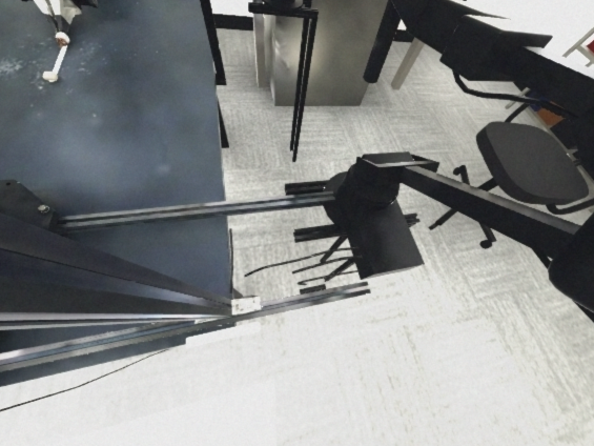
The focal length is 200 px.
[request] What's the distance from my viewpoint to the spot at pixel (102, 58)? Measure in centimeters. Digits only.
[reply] 50.9
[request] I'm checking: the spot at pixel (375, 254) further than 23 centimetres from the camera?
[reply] Yes
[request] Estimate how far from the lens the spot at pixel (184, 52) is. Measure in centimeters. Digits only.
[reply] 55.7
